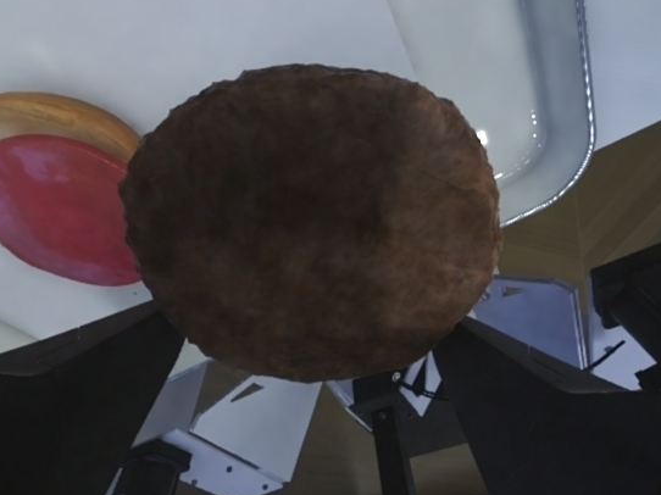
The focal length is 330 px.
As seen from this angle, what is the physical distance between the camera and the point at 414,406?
0.415 metres

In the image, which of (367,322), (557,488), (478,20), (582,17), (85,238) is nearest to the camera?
(557,488)

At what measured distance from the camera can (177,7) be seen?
0.448 ft

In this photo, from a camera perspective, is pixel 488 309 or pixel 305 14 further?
pixel 488 309

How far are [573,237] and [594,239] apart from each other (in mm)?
89

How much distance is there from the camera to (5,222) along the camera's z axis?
160 mm

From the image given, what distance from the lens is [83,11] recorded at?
13.6 centimetres

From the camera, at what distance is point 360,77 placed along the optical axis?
0.063 m

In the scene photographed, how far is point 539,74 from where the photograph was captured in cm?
15.6

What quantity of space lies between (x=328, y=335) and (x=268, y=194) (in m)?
0.043

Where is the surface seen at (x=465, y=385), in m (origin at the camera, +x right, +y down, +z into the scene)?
(0.036, 0.037, 0.087)

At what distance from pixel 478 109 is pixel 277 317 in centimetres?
14.5

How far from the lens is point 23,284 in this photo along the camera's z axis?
0.213 metres

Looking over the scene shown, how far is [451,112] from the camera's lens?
6.5cm

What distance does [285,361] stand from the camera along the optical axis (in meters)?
0.097

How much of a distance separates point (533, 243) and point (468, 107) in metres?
1.305

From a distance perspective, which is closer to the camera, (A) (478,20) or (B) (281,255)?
(B) (281,255)

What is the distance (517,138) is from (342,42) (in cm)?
10.1

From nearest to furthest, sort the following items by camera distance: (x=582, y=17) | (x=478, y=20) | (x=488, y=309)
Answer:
(x=582, y=17), (x=478, y=20), (x=488, y=309)

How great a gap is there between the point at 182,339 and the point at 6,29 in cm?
14.8

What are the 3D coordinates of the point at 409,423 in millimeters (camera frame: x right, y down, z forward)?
(153, 344, 625)

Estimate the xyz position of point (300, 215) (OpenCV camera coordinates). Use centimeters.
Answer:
(-0.7, -0.7, 7.3)
